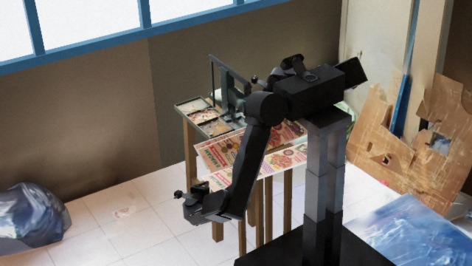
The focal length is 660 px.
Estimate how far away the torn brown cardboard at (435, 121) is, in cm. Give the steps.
Physical size ≈ 41.0 cm
Edge pixels: (423, 146), (457, 82)
Apparent size = sqrt((457 - 423)^2 + (146 - 82)^2) = 72 px
Depth = focal length * physical size / apparent size = 660 * 41.0 / 72 = 375.8 cm
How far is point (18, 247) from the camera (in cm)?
331.3
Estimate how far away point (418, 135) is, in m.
3.632
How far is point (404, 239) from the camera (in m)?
3.276
